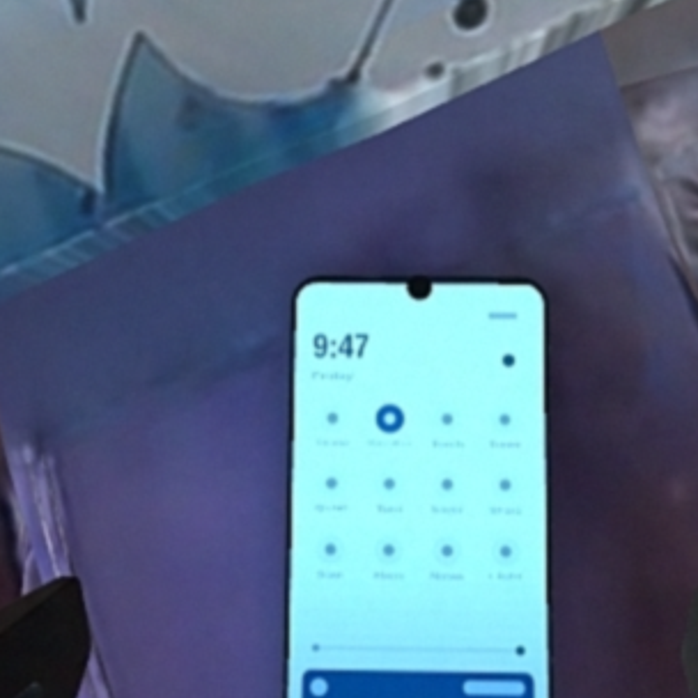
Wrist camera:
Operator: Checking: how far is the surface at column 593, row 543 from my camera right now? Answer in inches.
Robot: 8.1 inches.
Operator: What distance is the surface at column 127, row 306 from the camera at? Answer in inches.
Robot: 8.6 inches.
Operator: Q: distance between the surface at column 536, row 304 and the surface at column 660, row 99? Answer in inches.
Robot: 3.3 inches.
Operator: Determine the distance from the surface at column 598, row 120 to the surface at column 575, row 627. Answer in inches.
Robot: 5.9 inches.
